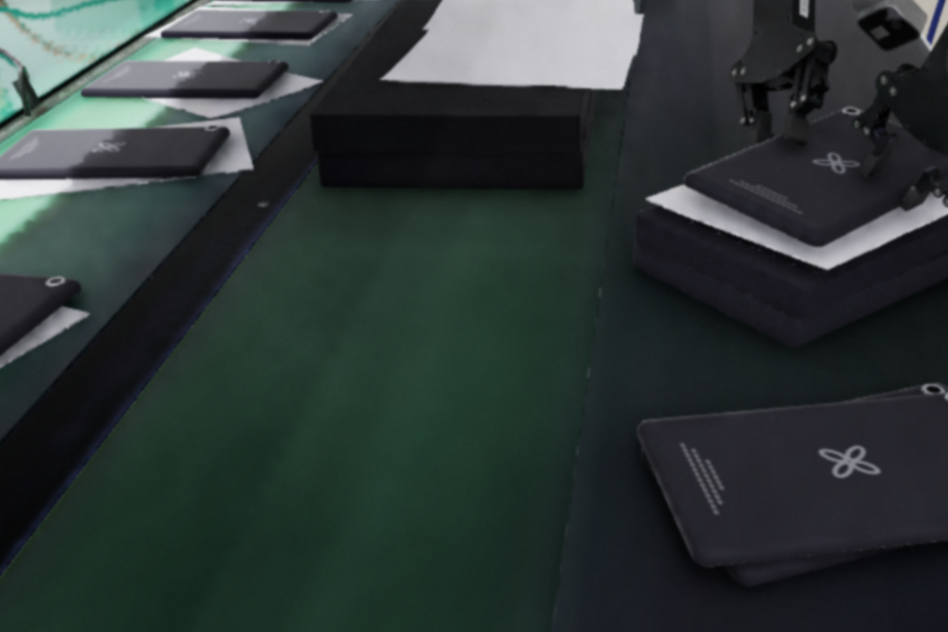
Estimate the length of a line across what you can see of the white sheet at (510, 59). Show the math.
Real size ~ 22.7 cm
Edges: (404, 56), (630, 63)
Apparent size = sqrt((630 - 404)**2 + (63 - 56)**2) = 226 px
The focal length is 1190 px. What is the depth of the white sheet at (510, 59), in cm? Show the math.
Distance from the camera = focal length * real size / apparent size = 1190 * 22.7 / 226 = 119.5 cm
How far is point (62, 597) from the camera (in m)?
0.598
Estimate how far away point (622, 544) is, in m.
0.610
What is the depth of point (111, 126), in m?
1.252
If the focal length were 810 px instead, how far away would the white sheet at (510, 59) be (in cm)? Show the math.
Distance from the camera = focal length * real size / apparent size = 810 * 22.7 / 226 = 81.4 cm
